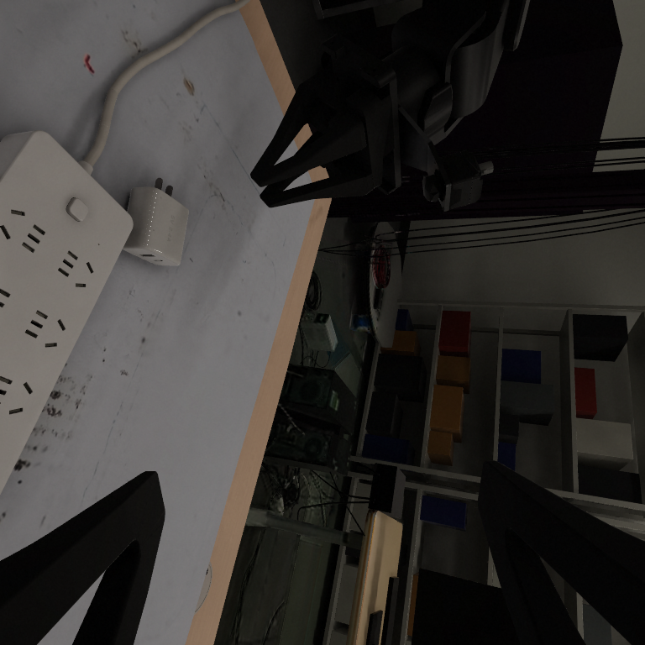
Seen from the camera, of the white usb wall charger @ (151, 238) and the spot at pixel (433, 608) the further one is the spot at pixel (433, 608).
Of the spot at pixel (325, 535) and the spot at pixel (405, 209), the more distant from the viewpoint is the spot at pixel (325, 535).
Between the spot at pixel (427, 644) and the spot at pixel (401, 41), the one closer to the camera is the spot at pixel (401, 41).
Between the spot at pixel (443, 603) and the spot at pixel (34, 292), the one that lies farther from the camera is the spot at pixel (443, 603).
